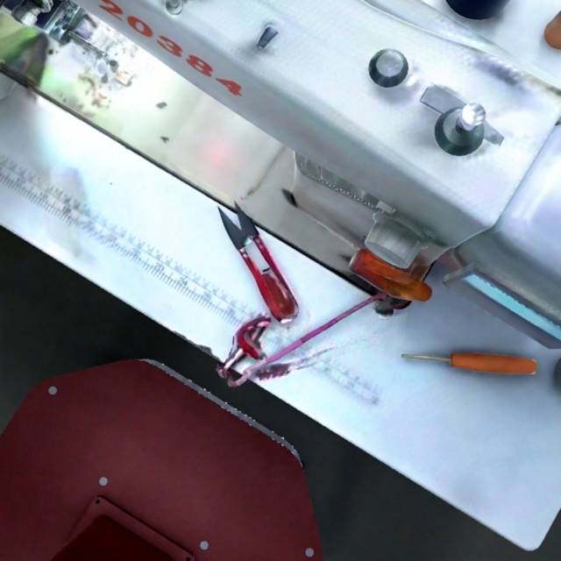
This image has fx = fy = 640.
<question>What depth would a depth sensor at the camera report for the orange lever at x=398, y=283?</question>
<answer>About 529 millimetres.</answer>
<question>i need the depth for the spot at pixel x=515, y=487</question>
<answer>About 567 millimetres.</answer>
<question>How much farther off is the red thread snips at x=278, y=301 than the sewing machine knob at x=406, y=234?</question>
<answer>About 135 millimetres.</answer>
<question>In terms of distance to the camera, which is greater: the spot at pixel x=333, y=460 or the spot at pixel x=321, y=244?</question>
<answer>The spot at pixel x=333, y=460.</answer>
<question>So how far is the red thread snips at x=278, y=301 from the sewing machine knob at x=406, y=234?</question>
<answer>About 169 millimetres.</answer>
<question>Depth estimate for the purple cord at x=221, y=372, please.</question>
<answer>About 575 millimetres.</answer>
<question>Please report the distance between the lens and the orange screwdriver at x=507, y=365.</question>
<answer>About 563 millimetres.</answer>
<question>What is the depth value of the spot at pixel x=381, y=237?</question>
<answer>About 446 millimetres.</answer>
